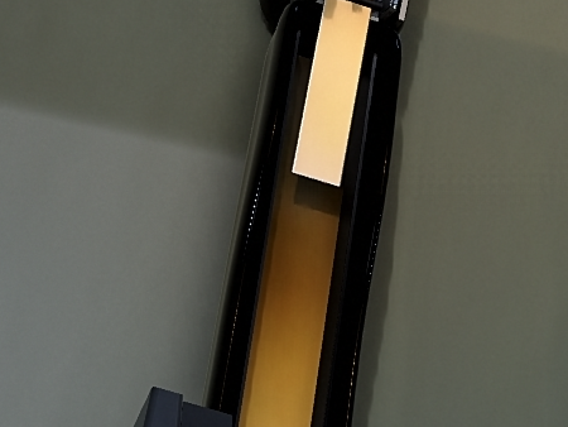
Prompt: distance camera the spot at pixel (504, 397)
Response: about 475mm

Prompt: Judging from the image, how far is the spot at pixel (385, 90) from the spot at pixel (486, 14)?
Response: about 44mm

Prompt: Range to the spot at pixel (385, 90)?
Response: about 466mm

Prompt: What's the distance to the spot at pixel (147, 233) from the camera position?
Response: about 464mm

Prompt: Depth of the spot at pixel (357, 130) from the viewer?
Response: about 467mm

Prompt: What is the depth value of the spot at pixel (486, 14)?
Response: about 501mm

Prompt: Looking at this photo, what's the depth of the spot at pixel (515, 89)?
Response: about 497mm

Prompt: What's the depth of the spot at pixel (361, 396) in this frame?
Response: about 467mm

